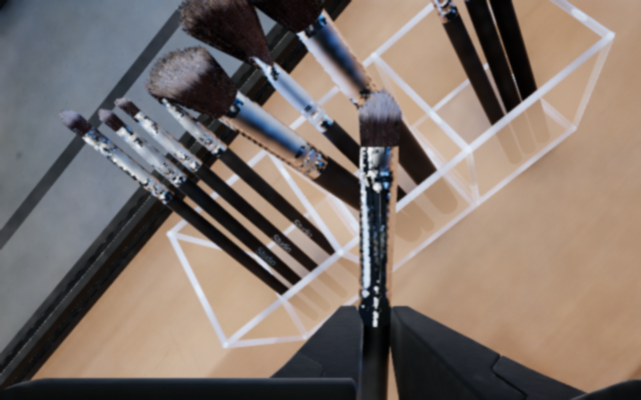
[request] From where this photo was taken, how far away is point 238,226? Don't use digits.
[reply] One hundred eighty-nine millimetres.
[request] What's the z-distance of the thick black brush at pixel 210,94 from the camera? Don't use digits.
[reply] One hundred forty-five millimetres.
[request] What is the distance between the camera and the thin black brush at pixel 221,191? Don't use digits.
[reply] One hundred seventy-eight millimetres.
